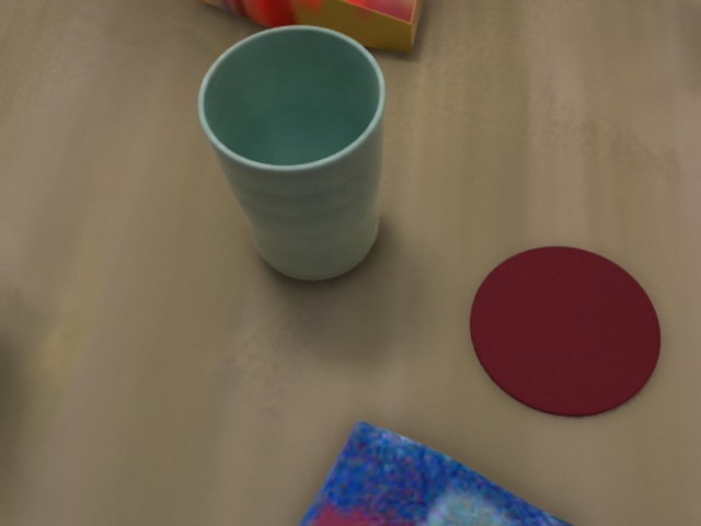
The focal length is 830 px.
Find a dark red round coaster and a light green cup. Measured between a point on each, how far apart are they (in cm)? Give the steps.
Dark red round coaster: pixel (559, 323), depth ~ 40.9 cm
Light green cup: pixel (305, 161), depth ~ 44.5 cm
Gap across the image ~ 15.2 cm
Depth gap = 44.5 - 40.9 = 3.6 cm
Total distance = sqrt(gap across the image**2 + depth gap**2) = sqrt(15.2**2 + 3.6**2) = 15.6 cm
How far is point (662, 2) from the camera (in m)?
0.516
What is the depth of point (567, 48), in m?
0.502
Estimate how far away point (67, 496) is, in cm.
38.3
